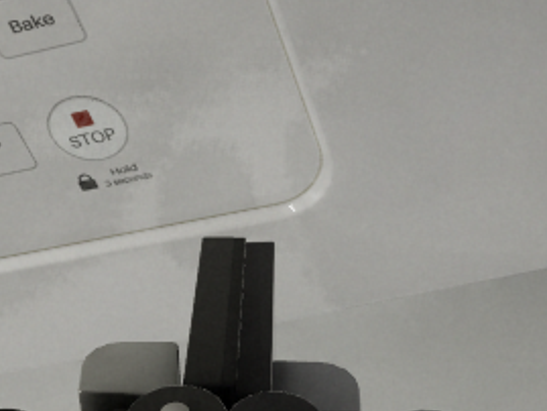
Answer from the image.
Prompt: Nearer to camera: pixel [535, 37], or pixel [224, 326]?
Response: It's pixel [224, 326].

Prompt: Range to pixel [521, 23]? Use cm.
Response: It's 22.2 centimetres away.

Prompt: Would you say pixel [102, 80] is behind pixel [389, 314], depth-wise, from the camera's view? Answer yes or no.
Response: No.

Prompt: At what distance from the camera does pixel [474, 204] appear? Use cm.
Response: 25.6 centimetres, roughly.

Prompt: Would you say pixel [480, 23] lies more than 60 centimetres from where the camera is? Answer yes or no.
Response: No.

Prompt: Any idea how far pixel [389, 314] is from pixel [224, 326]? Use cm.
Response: I'd say 18.8 centimetres.

